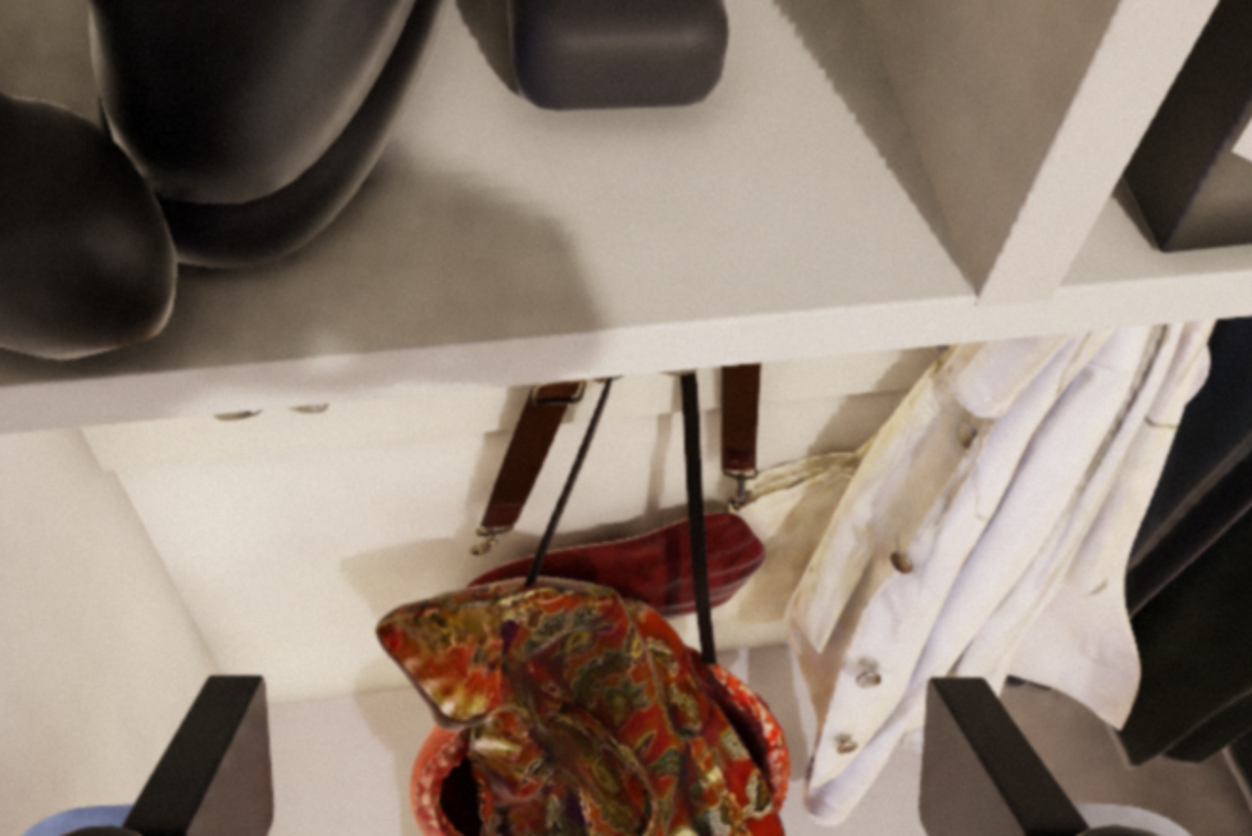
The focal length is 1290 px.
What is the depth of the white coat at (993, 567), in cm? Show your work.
True span ≈ 19.5 cm
Endpoints: (827, 530), (1123, 596)
Span in the image = sqrt((1123 - 827)^2 + (596 - 530)^2) = 303 px
Depth = focal length * true span / span in the image = 1290 * 19.5 / 303 = 83.0 cm
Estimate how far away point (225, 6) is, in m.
0.242
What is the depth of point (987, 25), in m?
0.272
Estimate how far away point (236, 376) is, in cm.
27.8
